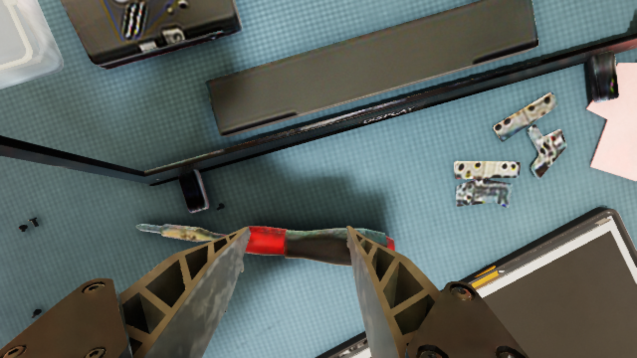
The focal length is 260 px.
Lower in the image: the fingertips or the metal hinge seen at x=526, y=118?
The fingertips are lower in the image.

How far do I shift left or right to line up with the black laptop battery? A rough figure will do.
Just about 0.04 metres to the right.

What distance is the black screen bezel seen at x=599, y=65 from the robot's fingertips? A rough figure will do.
Something like 0.22 metres.

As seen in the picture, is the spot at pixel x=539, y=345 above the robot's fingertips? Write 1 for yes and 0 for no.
0.

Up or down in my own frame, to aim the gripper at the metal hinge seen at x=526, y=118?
For pointing at the metal hinge seen at x=526, y=118, the required vertical shift in the gripper's frame is up.

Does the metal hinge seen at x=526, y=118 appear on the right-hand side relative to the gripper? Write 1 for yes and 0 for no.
1

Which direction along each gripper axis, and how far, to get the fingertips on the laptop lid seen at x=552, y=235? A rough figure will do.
The fingertips will meet the laptop lid seen at x=552, y=235 after a gripper-frame move of 0.17 metres to the right, 0.02 metres down and 0.04 metres forward.

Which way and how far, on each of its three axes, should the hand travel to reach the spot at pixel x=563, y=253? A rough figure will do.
0.17 metres to the right, 0.03 metres down and 0.03 metres forward in the gripper frame.

